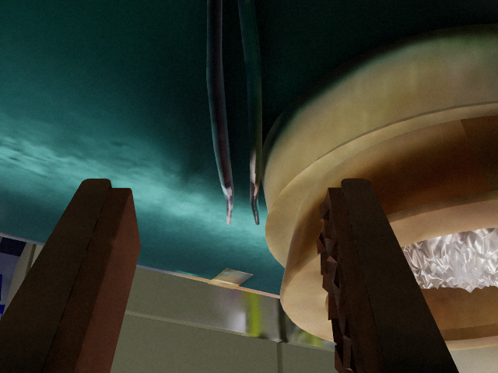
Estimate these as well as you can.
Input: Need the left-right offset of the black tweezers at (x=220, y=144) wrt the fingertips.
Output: Left by 0.4 cm
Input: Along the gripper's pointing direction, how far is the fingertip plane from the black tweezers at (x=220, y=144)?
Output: 5.6 cm
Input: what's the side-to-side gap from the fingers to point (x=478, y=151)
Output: Right by 4.9 cm
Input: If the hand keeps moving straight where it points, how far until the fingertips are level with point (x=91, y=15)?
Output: 5.4 cm
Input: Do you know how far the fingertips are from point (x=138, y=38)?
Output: 6.1 cm
